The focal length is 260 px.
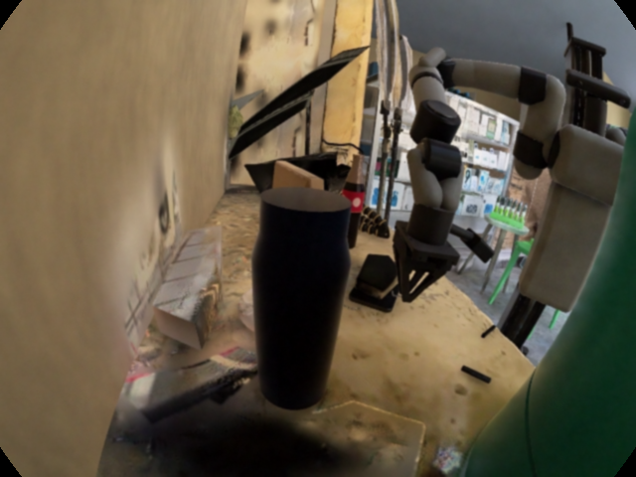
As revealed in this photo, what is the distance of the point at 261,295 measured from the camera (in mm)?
181

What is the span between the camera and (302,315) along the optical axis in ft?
0.577

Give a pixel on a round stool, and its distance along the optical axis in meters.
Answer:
[503,233], 1.347 meters

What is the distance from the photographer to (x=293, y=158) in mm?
992

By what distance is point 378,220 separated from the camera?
2.259ft

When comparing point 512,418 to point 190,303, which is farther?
point 190,303

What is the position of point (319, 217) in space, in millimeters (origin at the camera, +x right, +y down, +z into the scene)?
(1, -13, 155)

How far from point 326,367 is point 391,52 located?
0.743 m

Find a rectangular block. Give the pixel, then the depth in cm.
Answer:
(377, 281), 43.1 cm

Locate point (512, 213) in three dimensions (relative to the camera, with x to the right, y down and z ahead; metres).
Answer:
(1.225, -0.160, 1.333)

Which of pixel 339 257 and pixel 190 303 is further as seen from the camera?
pixel 190 303

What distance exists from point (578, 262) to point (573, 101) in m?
0.402

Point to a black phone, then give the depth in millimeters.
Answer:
[388, 303], 411 millimeters

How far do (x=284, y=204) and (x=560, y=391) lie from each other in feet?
0.716

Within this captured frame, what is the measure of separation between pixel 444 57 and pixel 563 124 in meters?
0.404

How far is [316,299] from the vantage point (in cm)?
17.3

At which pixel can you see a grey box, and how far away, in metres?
[189, 304], 0.295 metres

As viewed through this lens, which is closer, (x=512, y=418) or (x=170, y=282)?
(x=512, y=418)

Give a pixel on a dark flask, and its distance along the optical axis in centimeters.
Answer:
[297, 250], 16.2 centimeters

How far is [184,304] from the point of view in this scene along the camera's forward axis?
0.293 m

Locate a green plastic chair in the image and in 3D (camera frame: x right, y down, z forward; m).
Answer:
(527, 246), at (1.164, 0.047, 1.134)

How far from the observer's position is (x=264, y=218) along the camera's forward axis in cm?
16.7

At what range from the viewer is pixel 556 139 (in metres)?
0.356
